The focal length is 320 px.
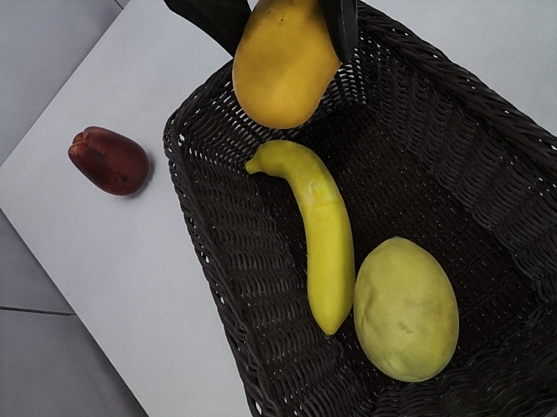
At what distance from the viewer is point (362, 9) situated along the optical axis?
0.739 ft

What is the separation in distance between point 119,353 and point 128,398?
43 millimetres

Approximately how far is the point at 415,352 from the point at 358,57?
0.741 ft

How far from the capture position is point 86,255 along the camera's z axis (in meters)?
0.39

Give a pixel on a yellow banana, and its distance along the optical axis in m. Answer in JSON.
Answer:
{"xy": [331, 279], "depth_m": 0.216}

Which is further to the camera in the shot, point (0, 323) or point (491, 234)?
point (0, 323)

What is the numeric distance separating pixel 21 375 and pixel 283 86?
0.988 ft

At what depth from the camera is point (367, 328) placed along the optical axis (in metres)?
0.18

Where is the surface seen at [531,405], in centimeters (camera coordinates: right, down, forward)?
(10.5, 8.2, 13.1)

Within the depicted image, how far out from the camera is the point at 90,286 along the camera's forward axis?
1.216ft

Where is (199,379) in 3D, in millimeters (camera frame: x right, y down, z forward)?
(-68, 149, 274)

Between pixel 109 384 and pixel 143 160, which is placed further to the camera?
pixel 143 160

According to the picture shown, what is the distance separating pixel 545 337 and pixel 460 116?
0.422 ft

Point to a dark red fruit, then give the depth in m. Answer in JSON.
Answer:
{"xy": [98, 156], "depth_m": 0.344}

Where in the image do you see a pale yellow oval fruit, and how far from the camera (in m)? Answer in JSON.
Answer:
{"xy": [415, 300], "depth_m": 0.168}

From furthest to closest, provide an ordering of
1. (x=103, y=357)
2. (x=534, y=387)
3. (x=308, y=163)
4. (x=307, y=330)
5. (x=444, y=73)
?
1. (x=103, y=357)
2. (x=308, y=163)
3. (x=307, y=330)
4. (x=444, y=73)
5. (x=534, y=387)

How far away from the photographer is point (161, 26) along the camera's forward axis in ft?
1.75

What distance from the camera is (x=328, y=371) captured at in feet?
0.68

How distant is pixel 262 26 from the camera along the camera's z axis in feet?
0.56

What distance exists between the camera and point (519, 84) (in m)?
0.26
